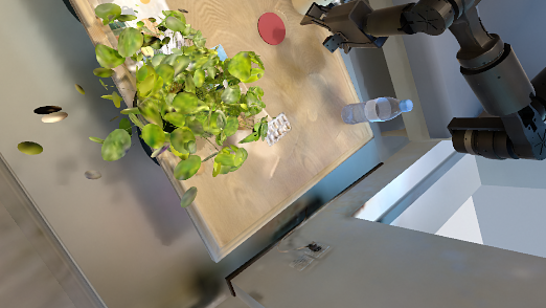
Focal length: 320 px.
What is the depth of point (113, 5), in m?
0.542
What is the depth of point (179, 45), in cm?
75.0
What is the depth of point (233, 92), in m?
0.578
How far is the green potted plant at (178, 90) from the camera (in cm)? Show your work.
True span ≈ 31.0 cm
Opposite edges: (177, 180), (180, 8)
Apparent span = sqrt((180 - 177)^2 + (180 - 8)^2) = 172 px
Depth = focal length * true span / apparent span = 320 * 31.0 / 172 = 57.7 cm
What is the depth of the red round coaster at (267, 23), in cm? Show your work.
True span ≈ 8.9 cm
Opposite edges: (271, 12), (271, 45)
Apparent span = 45 - 12 = 33 px
Depth = focal length * true span / apparent span = 320 * 8.9 / 33 = 86.3 cm
